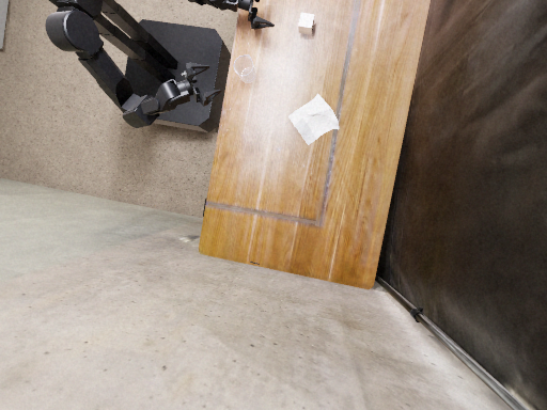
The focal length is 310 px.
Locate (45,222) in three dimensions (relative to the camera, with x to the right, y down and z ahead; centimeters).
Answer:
(-101.6, 7.9, 136.1)

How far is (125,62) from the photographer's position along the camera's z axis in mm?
2230

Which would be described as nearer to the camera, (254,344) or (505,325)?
(505,325)

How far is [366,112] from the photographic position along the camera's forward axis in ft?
3.944

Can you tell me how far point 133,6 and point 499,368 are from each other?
278.8 centimetres

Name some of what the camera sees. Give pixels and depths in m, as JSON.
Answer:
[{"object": "small white box", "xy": [305, 27], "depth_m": 1.171}, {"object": "clear measuring cup", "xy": [245, 65], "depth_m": 1.235}, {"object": "white tissue", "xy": [306, 120], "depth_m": 1.215}]

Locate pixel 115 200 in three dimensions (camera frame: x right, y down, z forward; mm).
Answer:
(-1175, -36, 2278)

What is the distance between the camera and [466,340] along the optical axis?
687 mm

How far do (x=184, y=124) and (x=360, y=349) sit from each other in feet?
5.549

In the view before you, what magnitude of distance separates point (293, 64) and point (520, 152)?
2.989 ft

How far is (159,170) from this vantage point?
222.8 cm

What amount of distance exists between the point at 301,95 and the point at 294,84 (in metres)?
0.053

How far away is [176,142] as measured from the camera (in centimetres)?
220.5

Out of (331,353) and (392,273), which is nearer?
(331,353)

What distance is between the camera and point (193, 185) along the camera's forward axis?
220.2 centimetres

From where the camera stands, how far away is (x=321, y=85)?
4.001 ft

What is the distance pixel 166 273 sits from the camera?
1010mm

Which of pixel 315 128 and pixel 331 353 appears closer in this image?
pixel 331 353
